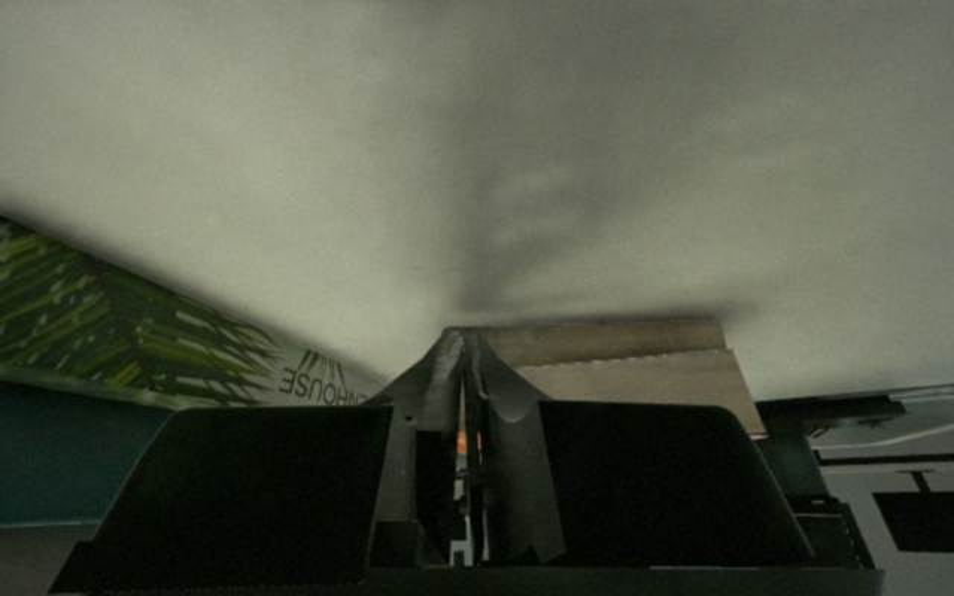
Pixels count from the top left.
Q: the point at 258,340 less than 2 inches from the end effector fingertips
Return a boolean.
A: false
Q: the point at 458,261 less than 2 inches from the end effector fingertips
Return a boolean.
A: true
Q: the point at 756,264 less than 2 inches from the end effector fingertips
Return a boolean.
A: false
